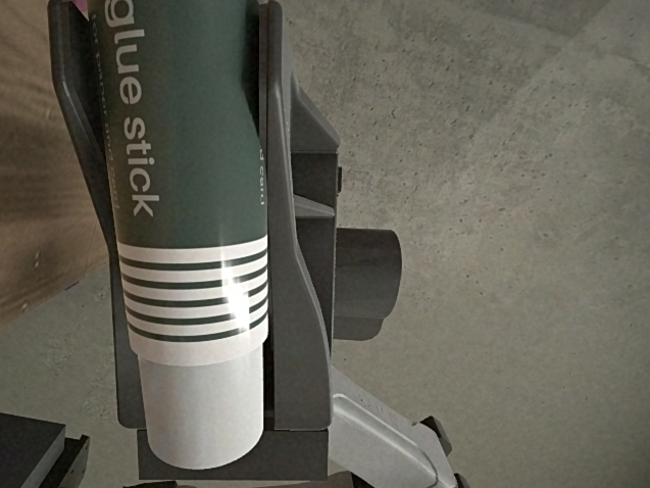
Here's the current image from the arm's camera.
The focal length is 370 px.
| depth at pixel (x=512, y=48) (cm) | 87.4 |
| depth at pixel (x=591, y=436) (cm) | 110.3 |
| depth at pixel (x=91, y=194) (cm) | 6.2 |
| depth at pixel (x=480, y=242) (cm) | 93.5 |
| depth at pixel (x=411, y=17) (cm) | 82.2 |
| depth at pixel (x=525, y=238) (cm) | 95.6 |
